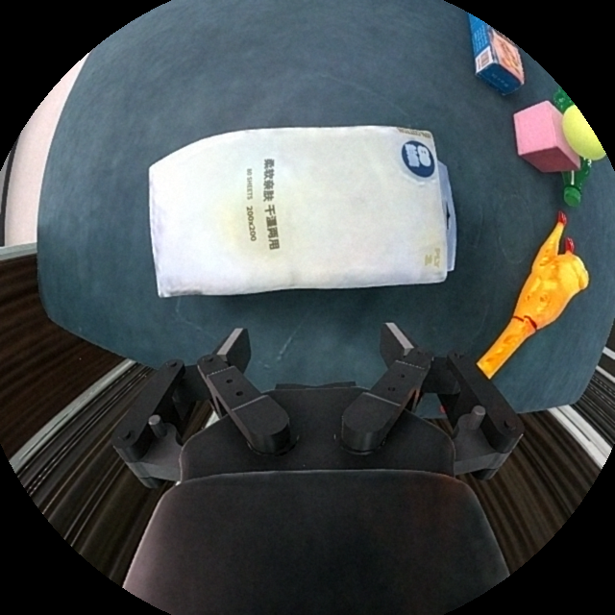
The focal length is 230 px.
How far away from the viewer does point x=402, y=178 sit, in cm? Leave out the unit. 12.1
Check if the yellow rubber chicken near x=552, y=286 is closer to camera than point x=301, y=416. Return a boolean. false
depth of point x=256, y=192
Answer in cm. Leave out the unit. 12.7
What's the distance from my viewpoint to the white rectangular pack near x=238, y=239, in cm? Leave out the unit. 13.9
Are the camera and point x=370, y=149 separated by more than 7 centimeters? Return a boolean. true
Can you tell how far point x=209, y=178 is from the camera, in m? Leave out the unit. 0.129
